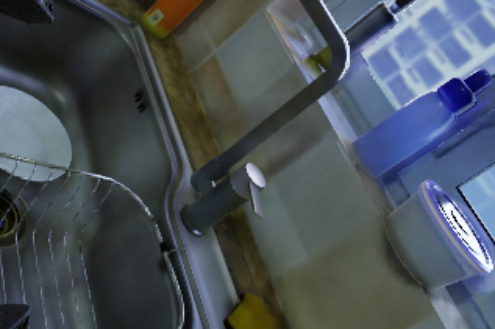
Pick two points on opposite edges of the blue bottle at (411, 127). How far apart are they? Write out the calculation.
Physical size ≈ 22.5 cm
Edge pixels: (358, 165), (488, 74)
Size in the image = √((488 − 358)² + (165 − 74)²) = 159 px
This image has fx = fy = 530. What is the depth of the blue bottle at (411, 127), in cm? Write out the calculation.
Depth = focal length × physical size ÷ size in the image = 530 × 22.5 ÷ 159 = 75.0 cm
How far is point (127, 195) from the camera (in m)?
0.879
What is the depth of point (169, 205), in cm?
77.4
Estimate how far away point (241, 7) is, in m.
1.041
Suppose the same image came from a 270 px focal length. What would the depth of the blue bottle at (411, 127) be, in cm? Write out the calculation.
Depth = focal length × physical size ÷ size in the image = 270 × 22.5 ÷ 159 = 38.2 cm
